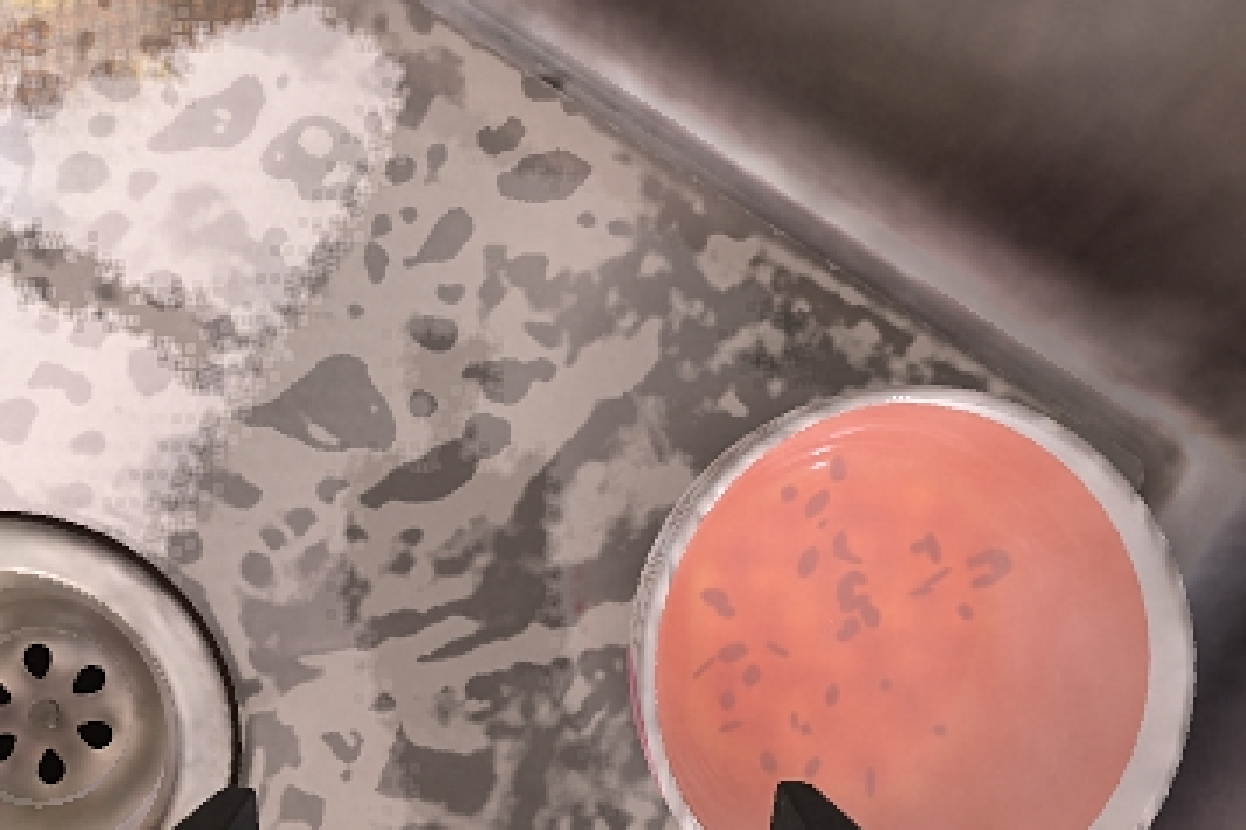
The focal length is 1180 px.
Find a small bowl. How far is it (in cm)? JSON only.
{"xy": [985, 604], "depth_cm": 28.9}
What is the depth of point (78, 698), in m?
0.32
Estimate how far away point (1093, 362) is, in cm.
29.6
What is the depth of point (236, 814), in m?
0.10
